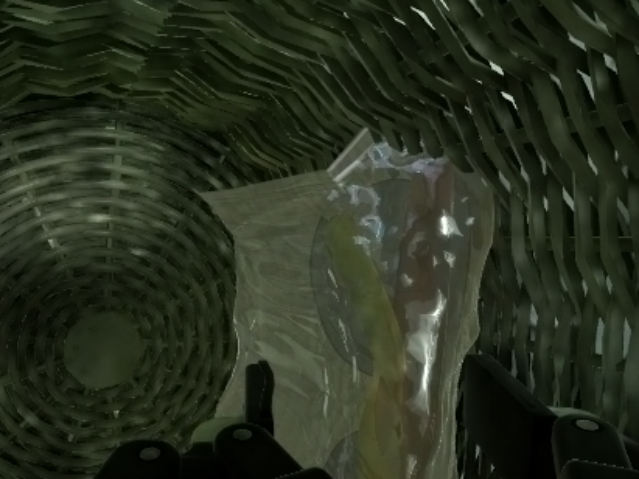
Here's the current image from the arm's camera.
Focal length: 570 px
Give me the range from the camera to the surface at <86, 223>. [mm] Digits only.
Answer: 193
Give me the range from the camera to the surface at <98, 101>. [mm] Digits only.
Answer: 194
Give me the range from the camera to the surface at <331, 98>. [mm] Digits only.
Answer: 163
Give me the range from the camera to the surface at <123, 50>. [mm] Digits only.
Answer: 161
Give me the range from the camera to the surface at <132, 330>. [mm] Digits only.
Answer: 199
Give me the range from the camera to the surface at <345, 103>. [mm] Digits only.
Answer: 158
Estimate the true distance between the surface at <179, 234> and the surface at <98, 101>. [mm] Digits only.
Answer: 53
